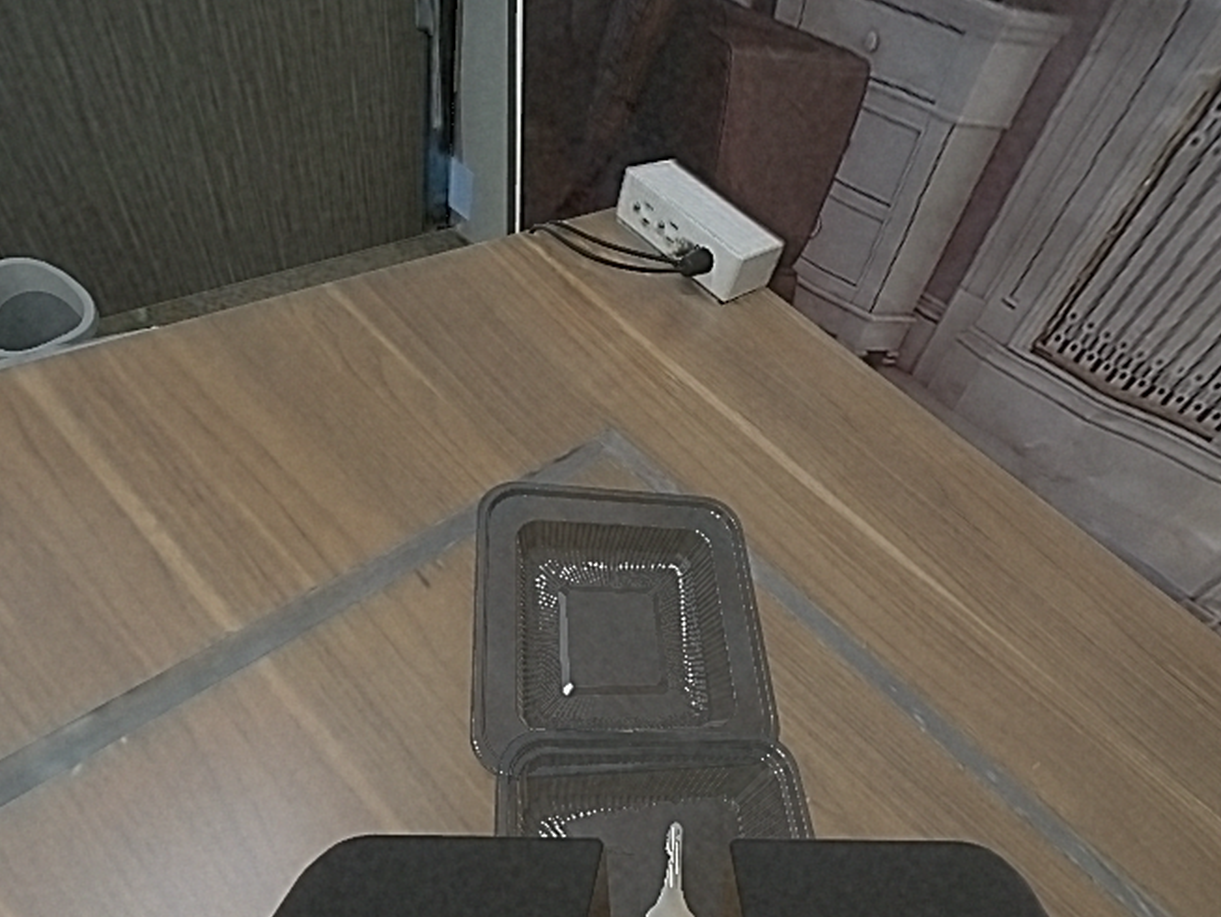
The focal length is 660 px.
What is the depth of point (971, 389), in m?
0.560
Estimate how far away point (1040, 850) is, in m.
0.368
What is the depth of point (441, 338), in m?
0.461
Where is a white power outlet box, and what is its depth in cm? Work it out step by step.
Pixel: (745, 260)
Edge pixels: (625, 175), (767, 284)
Size in pixels = sqrt((767 - 625)^2 + (284 - 175)^2) = 179 px
True size: about 15.6 cm
Distance from the camera = focal length * true size / size in pixels = 660 * 15.6 / 179 = 57.5 cm
